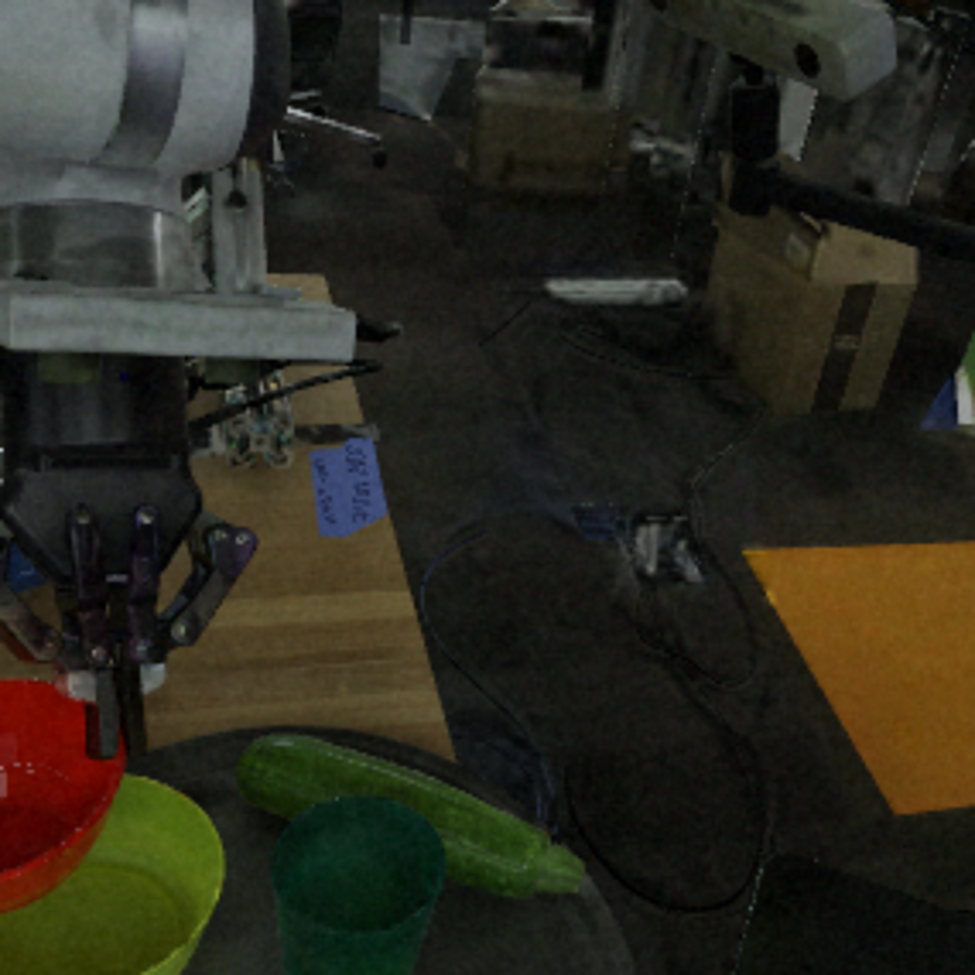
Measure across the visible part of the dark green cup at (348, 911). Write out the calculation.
True size ≈ 6.9 cm
Endpoints: (270, 885), (423, 936)
Size in pixels = √((423 − 270)² + (936 − 885)²) = 161 px
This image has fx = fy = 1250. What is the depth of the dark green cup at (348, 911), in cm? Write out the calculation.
Distance = focal length × true size / size in pixels = 1250 × 6.9 / 161 = 53.6 cm
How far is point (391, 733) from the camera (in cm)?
72.5
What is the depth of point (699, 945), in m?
1.545
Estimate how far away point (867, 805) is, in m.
1.797
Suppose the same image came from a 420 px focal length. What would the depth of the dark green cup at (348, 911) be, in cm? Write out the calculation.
Distance = focal length × true size / size in pixels = 420 × 6.9 / 161 = 18.0 cm
